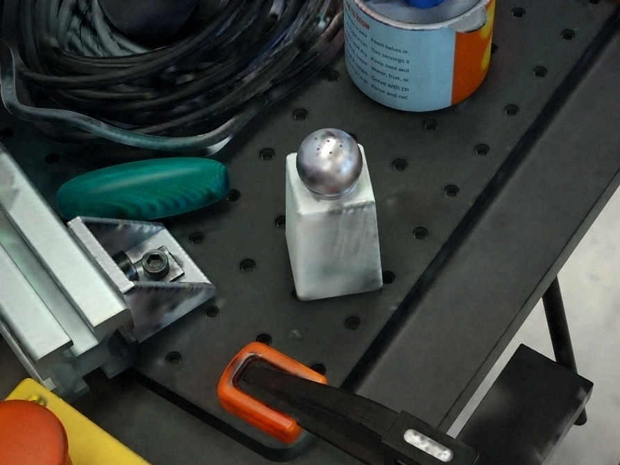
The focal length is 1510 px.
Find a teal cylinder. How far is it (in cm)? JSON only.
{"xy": [78, 196], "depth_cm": 60.3}
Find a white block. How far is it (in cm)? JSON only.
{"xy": [315, 232], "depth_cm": 56.4}
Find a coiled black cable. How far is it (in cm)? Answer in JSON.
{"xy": [131, 87], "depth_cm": 63.6}
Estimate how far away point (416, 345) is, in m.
0.60
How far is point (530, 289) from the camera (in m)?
0.62
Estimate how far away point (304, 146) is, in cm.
54.7
